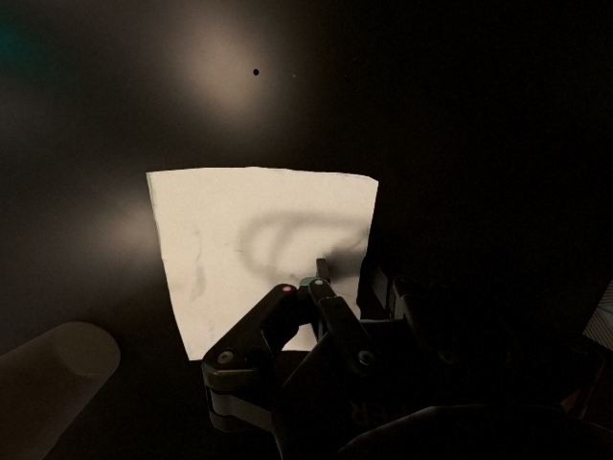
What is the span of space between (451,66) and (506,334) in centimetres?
15.7

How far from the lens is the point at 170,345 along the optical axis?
18.8 centimetres

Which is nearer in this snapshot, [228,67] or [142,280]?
[228,67]

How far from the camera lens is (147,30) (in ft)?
0.432

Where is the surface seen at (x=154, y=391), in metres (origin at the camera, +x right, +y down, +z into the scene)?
(-0.143, 0.152, 0.200)

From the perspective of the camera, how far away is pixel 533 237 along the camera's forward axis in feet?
0.540

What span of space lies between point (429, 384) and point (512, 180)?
0.166 metres

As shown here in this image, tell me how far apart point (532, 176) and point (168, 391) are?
35.2 cm

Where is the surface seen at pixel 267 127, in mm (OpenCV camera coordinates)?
(-26, -70, 145)

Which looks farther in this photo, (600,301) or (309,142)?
(600,301)

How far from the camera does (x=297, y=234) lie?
6.33 inches

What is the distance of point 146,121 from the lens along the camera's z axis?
0.144 meters

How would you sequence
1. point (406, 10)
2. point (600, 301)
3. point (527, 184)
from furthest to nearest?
point (600, 301), point (527, 184), point (406, 10)

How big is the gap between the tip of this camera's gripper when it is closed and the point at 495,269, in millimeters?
120

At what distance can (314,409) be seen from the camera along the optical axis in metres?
0.059

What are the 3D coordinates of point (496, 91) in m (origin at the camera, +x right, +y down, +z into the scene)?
(0.125, -0.091, 0.140)

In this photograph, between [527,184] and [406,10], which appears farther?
[527,184]

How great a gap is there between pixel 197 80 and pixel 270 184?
0.263ft

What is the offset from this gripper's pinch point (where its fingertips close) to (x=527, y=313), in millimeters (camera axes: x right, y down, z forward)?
(156, 40, 12)

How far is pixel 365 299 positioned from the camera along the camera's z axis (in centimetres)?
17.7

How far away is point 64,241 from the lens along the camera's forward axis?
16.5cm

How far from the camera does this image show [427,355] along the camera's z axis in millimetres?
69

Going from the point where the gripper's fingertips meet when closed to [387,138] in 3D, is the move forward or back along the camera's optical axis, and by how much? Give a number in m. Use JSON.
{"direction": "back", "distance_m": 0.022}

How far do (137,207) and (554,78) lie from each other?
0.981 feet

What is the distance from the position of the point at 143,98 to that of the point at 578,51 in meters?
0.282

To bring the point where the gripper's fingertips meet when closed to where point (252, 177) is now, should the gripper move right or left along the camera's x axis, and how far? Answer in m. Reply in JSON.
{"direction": "left", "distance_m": 0.070}

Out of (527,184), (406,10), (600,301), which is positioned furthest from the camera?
(600,301)
